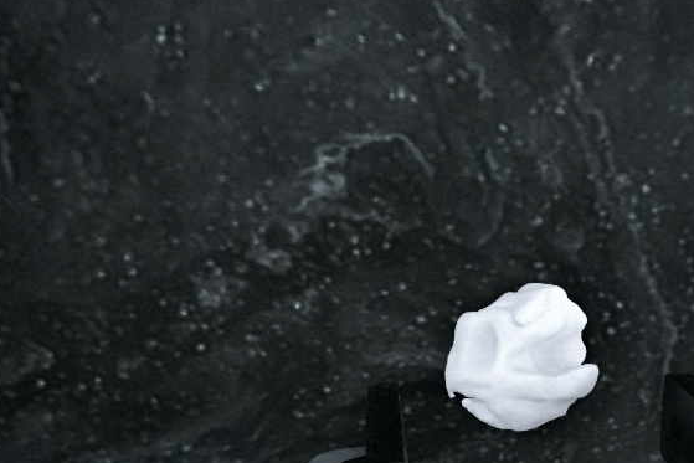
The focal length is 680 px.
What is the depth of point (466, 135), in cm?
16.7
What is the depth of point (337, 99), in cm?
16.4
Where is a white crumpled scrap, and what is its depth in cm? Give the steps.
Position in the image: (518, 340)
Opposite edges: (448, 393), (580, 333)
Size in the image = √((580 - 448)² + (393 - 333)²) = 145 px
Physical size ≈ 3.8 cm
Distance = focal length × physical size / size in the image = 680 × 3.8 / 145 = 17.8 cm
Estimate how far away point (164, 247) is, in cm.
17.4
